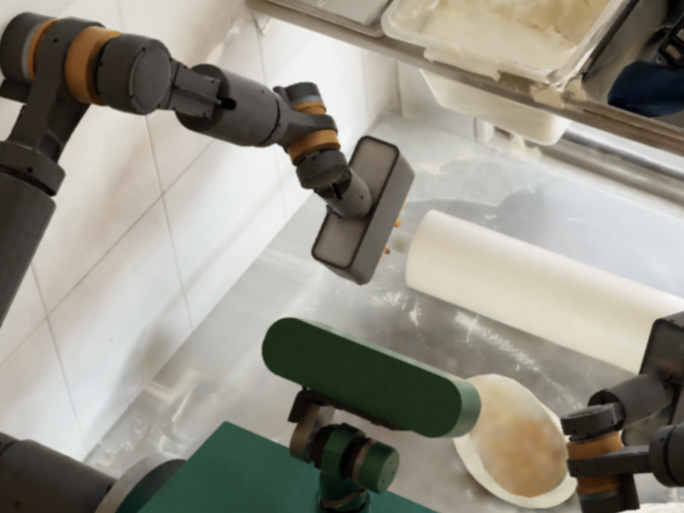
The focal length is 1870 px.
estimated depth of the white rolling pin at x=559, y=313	1.99 m
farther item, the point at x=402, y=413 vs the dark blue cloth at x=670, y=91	the dark blue cloth at x=670, y=91
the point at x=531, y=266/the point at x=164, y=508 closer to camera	the point at x=164, y=508
